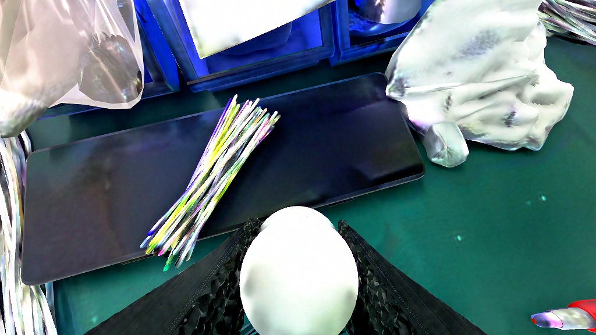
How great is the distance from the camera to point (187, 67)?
13.9 centimetres

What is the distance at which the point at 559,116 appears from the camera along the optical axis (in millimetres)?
170

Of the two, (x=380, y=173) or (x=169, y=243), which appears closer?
(x=169, y=243)

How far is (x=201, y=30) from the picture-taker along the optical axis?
134 mm

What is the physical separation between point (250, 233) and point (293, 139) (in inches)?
3.50

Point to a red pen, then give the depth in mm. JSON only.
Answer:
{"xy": [584, 315], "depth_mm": 103}

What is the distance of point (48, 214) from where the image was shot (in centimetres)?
13.4

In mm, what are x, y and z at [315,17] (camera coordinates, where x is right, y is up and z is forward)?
(15, 125, 152)

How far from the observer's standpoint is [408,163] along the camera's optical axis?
147 mm

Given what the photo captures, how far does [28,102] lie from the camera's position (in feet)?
0.412

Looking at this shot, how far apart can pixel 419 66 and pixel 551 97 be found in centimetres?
13.2

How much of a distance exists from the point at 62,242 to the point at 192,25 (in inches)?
7.16

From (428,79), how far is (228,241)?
0.182 meters

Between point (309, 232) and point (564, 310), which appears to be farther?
point (564, 310)

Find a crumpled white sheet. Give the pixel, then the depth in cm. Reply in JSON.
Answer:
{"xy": [438, 84], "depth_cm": 14.6}

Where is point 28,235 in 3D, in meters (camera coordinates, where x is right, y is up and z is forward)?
(-0.194, -0.049, 0.131)

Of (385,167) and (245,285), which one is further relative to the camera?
(385,167)

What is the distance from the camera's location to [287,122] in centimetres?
15.3

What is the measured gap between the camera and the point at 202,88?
0.151 metres
